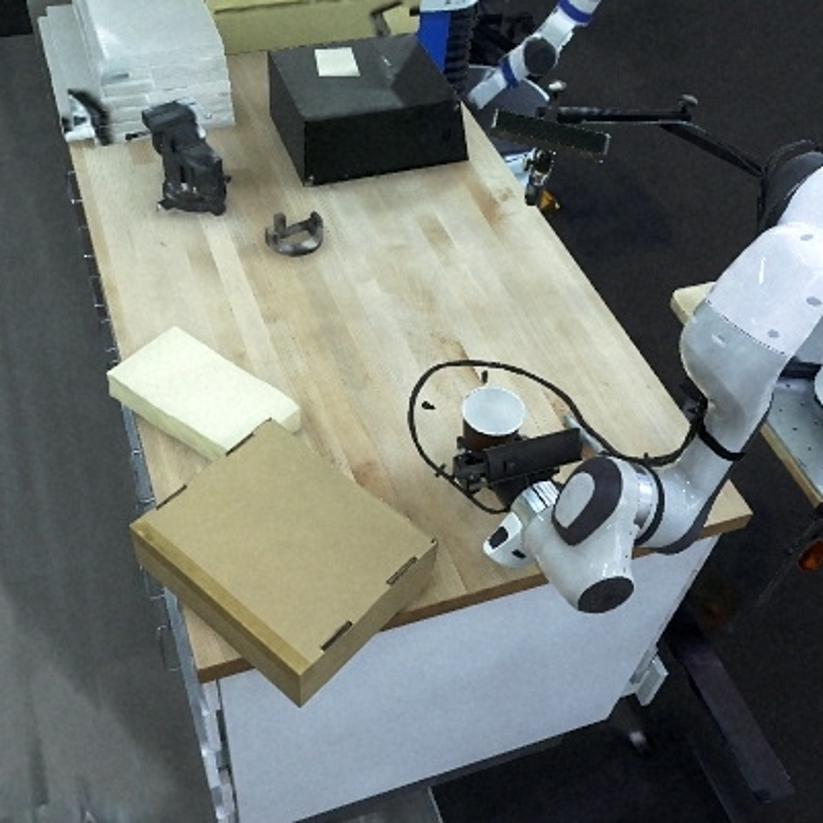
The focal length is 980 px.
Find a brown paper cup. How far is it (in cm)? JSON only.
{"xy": [488, 418], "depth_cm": 141.6}
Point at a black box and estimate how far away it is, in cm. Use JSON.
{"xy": [354, 103], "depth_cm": 178.0}
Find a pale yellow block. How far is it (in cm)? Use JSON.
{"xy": [196, 414], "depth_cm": 140.2}
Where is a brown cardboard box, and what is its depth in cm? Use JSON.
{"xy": [219, 550], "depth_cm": 121.7}
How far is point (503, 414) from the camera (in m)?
1.402
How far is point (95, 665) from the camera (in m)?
2.127
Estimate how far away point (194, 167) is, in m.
1.691
